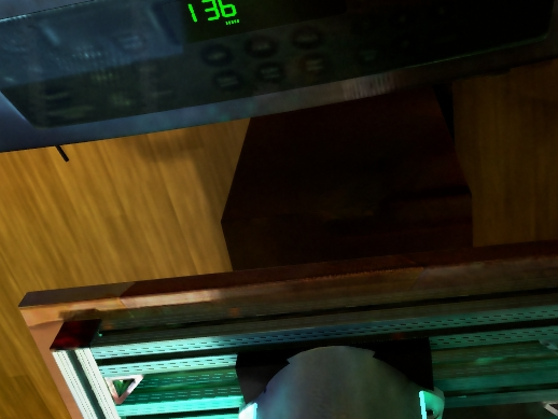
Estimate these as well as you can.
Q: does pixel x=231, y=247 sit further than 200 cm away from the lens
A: No
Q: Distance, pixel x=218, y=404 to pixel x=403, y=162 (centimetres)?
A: ~46 cm
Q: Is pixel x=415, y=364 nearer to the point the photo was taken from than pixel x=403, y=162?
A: Yes
